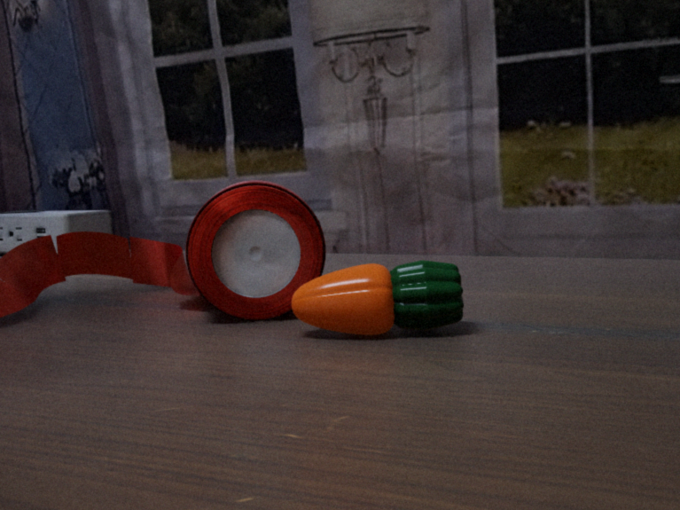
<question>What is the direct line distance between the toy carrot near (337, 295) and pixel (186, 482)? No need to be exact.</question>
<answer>The distance is about 19 cm.</answer>
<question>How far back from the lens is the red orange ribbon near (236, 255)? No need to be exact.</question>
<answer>About 48 cm.</answer>
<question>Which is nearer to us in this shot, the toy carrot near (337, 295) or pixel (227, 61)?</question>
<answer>Looks like the toy carrot near (337, 295).</answer>
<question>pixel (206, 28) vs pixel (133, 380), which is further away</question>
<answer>That would be pixel (206, 28).</answer>
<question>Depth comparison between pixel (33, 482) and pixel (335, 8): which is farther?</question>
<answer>I think pixel (335, 8).</answer>
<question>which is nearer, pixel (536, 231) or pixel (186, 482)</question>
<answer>It looks like pixel (186, 482) is nearer.</answer>
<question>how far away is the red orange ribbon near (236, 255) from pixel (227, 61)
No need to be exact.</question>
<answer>About 38 cm apart.</answer>
